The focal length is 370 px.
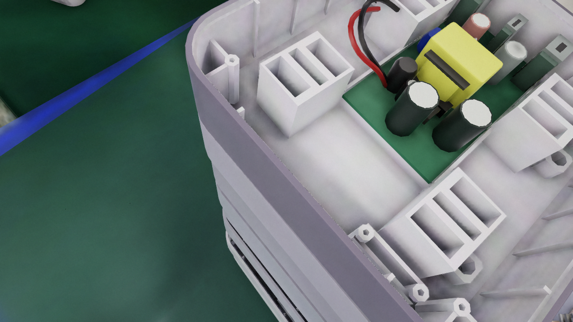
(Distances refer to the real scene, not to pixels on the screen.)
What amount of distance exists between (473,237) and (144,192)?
31.9 centimetres

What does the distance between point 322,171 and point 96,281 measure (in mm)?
292

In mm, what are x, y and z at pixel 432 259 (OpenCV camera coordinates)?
(31, 21, 77)

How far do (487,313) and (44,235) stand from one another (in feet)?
1.15

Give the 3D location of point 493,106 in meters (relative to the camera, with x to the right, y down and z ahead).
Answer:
(0.060, -0.016, 0.106)

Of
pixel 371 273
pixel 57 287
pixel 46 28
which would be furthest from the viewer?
pixel 46 28

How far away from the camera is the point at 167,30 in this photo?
0.44 m

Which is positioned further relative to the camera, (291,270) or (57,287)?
(57,287)

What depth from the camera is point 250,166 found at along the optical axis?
0.09 metres

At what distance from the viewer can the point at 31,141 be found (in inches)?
13.83

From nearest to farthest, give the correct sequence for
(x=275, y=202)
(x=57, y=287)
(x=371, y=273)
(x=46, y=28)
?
(x=371, y=273) → (x=275, y=202) → (x=57, y=287) → (x=46, y=28)

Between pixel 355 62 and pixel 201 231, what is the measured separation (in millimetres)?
265

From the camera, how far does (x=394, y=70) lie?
0.321ft

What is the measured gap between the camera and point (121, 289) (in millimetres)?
311

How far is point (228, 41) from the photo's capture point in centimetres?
9.5

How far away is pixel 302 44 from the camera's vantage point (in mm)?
91

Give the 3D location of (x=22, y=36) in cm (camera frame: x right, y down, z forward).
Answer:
(-30.0, -14.2, 41.5)

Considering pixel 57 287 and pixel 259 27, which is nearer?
pixel 259 27

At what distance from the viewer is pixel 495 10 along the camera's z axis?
0.11 metres

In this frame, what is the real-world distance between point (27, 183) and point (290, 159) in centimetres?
33.8

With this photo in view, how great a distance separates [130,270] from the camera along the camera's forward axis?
31.7 centimetres

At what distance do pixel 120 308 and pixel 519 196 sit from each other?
0.31m
